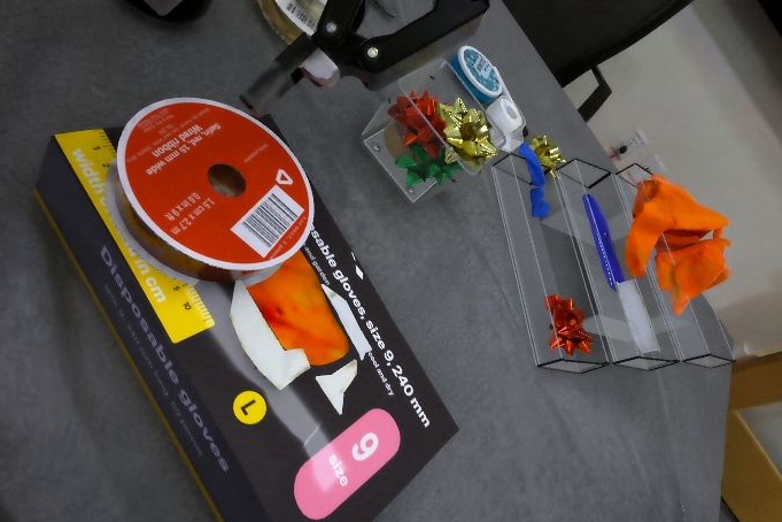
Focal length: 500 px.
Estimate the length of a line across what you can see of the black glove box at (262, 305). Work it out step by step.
Physical size ~ 13.9 cm
Endpoints: (137, 377), (354, 254)
Size in pixels = sqrt((354 - 137)**2 + (377 - 254)**2) = 249 px
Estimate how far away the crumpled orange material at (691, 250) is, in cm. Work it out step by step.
Physical size ~ 12.9 cm
Endpoints: (632, 217), (729, 271)
Size in pixels = sqrt((729 - 632)**2 + (271 - 217)**2) = 111 px
Distance = focal length * physical size / size in pixels = 500 * 12.9 / 111 = 58.1 cm
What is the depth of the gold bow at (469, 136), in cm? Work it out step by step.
Physical size ~ 6.9 cm
Endpoints: (456, 99), (482, 172)
Size in pixels = sqrt((482 - 456)**2 + (172 - 99)**2) = 77 px
Distance = focal length * physical size / size in pixels = 500 * 6.9 / 77 = 44.8 cm
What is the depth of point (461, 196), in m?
0.537
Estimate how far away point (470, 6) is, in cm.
20.2
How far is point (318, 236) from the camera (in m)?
0.311
